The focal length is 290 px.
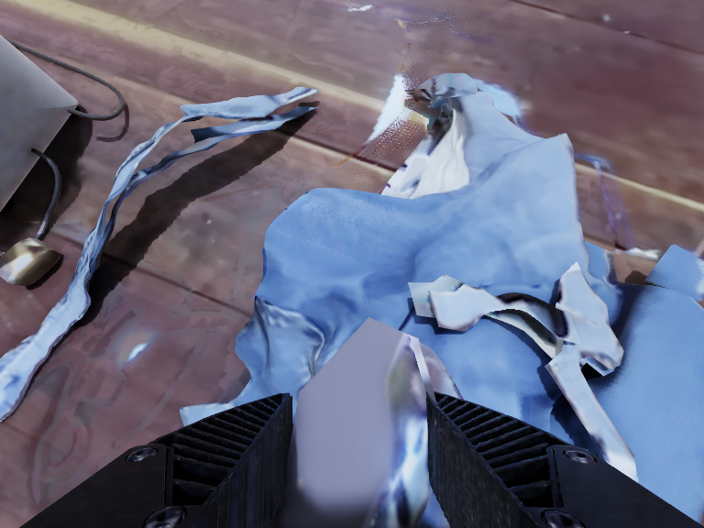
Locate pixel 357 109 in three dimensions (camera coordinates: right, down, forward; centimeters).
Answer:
(0.5, -13.3, 25.0)

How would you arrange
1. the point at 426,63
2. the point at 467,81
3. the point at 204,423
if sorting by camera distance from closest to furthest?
the point at 204,423
the point at 467,81
the point at 426,63

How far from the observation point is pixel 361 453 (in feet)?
0.30

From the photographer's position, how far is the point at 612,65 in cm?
26.3

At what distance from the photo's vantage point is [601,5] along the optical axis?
281mm

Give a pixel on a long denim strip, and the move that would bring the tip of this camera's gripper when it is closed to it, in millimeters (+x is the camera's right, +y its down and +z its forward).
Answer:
(125,181), offset (-144, -112, 74)

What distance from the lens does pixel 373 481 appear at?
9.0cm

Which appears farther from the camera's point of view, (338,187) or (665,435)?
(338,187)

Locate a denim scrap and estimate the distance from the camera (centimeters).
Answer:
(451, 304), 14.1 centimeters

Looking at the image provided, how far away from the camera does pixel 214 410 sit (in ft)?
0.57

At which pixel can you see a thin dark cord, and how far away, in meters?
[41, 232], 0.217 meters

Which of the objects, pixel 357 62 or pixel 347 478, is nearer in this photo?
pixel 347 478

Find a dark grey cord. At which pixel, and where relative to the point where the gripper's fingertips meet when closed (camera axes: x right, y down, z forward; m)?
(74, 69), offset (-0.247, -0.232, 0.149)

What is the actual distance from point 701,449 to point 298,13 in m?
0.41

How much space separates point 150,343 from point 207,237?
8.3cm

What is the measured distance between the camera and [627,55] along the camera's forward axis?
26.6 cm

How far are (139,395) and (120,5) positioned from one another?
0.36 metres

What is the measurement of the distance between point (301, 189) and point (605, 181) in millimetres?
245

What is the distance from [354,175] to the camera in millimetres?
234

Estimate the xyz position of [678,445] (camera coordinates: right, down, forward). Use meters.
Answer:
(0.150, 0.083, 0.133)

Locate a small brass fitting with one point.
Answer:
[39, 258]

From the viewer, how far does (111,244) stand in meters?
0.22
